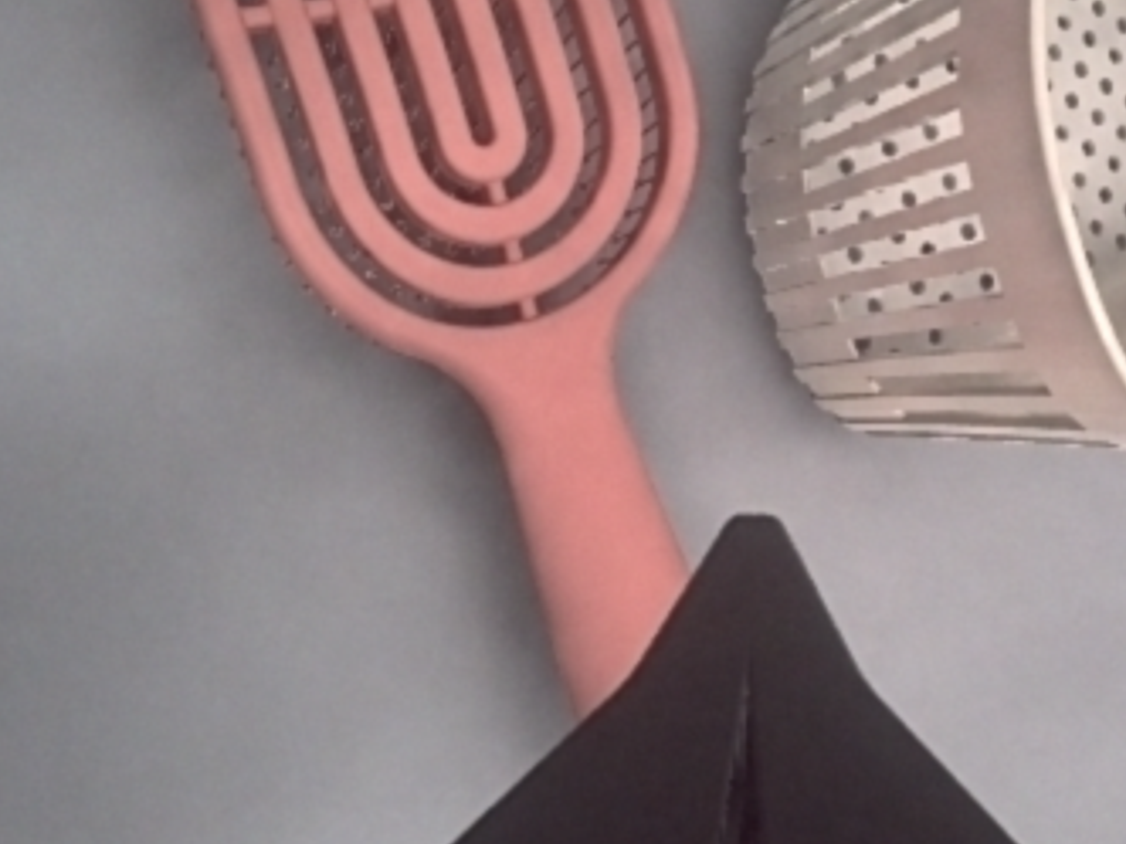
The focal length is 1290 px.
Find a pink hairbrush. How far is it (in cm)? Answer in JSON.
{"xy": [612, 577], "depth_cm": 21.6}
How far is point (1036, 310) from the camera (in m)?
0.185
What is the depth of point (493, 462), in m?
0.239
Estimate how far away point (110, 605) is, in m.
0.209
